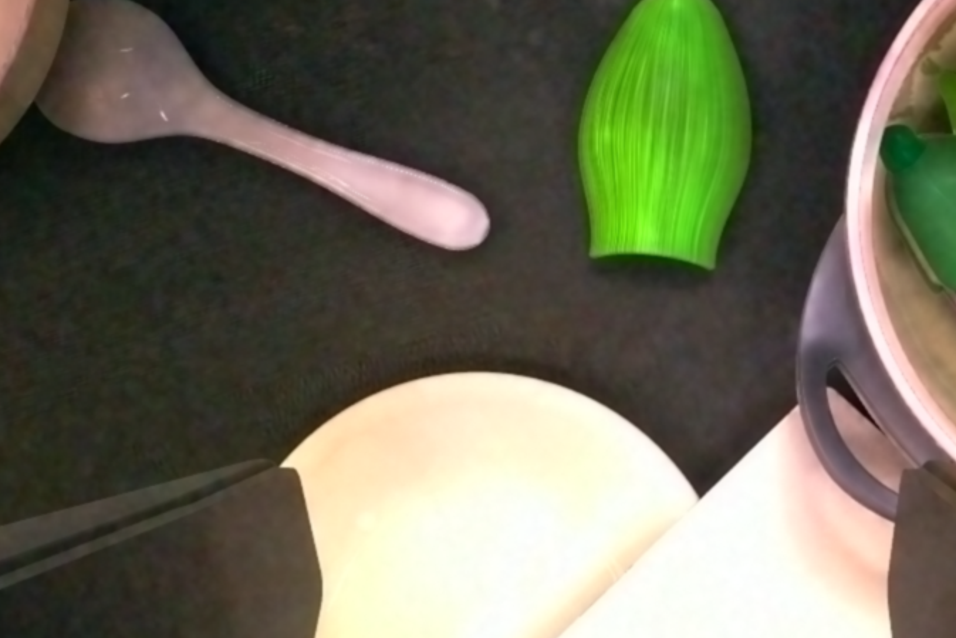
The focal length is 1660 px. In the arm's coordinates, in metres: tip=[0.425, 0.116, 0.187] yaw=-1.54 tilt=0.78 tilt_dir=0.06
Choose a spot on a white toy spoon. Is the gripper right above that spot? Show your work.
White toy spoon: at (111, 100)
Where the gripper would land: (688, 414)
Offset right in the image ≈ -0.115 m
Offset up in the image ≈ 0.064 m
Image right, in the arm's axes = (cos(yaw), sin(yaw)) = (cos(-1.54), sin(-1.54)) = (0.031, -1.000)
Image up, in the arm's axes = (-sin(yaw), cos(yaw)) = (1.000, 0.031)
Move = offset right * image right + offset up * image up = -0.115 * (0.031, -1.000) + 0.064 * (1.000, 0.031) = (0.060, 0.117) m
Goal = tip + move = (0.425, 0.116) + (0.060, 0.117) = (0.485, 0.233) m
Length of the move = sqrt(0.060^2 + 0.117^2) = 0.131 m
Lined up (within 0.02 m)? 0.131 >= 0.02, so no
